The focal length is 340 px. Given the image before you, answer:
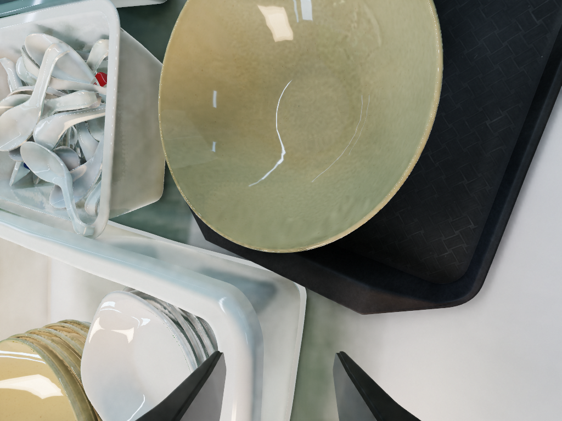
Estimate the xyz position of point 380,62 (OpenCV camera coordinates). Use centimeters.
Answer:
(7.3, -10.8, 24.8)

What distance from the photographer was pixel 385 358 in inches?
11.62

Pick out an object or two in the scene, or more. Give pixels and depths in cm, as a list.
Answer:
- white spoon (28, 111): 40.2 cm

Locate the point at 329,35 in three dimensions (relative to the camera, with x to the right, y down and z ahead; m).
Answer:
(0.039, -0.141, 0.273)

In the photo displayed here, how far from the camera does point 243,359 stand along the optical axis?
185 millimetres

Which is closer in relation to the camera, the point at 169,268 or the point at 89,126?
the point at 169,268

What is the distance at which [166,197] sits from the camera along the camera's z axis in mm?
419

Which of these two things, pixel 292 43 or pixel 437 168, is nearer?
pixel 437 168

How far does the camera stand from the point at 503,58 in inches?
9.29

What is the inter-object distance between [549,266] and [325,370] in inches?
8.04

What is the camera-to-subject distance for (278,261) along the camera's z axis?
30.1 cm

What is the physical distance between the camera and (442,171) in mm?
260

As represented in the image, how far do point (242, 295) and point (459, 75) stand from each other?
0.722 feet

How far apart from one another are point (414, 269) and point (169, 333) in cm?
20.2

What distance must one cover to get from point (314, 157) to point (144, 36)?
286mm

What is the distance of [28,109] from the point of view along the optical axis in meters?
0.400

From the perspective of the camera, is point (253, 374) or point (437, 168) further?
point (437, 168)

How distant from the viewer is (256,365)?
189 mm
